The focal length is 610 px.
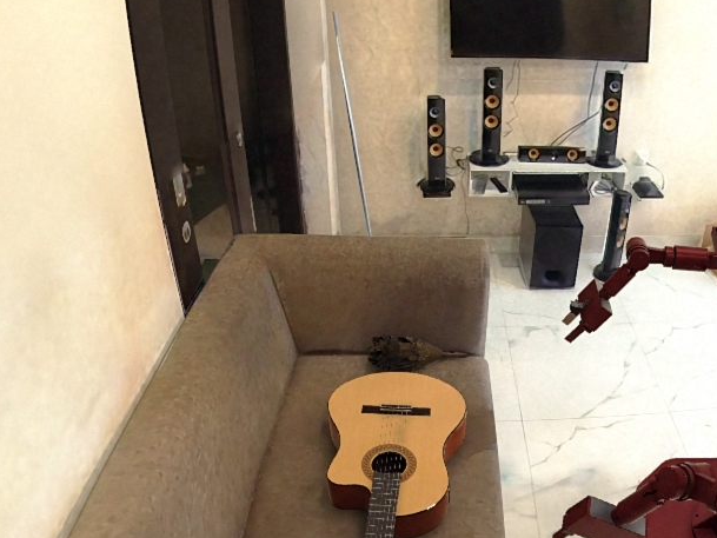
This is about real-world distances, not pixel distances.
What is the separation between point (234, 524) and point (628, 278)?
1155mm

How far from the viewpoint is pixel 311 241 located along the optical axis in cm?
185.7

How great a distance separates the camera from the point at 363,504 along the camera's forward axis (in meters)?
1.376

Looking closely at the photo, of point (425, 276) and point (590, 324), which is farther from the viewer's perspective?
point (425, 276)

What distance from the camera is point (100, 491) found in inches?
40.38

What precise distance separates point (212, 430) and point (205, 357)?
0.183 meters

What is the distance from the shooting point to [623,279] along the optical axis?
4.901ft

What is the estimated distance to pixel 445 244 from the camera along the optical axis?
5.973ft

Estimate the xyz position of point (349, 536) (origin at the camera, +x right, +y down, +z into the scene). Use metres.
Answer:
(-0.024, 0.624, 1.329)

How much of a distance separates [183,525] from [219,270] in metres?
0.807

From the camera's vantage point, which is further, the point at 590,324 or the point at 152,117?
the point at 590,324

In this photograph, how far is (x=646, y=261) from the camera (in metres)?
1.468

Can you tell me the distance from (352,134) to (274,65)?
19.76 inches

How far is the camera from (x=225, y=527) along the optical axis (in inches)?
49.82

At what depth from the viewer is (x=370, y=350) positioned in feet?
5.915

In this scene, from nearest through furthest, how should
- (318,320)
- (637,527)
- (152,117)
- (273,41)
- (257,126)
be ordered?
(637,527), (152,117), (318,320), (273,41), (257,126)

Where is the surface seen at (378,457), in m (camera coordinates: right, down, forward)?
(0.051, 0.492, 1.538)
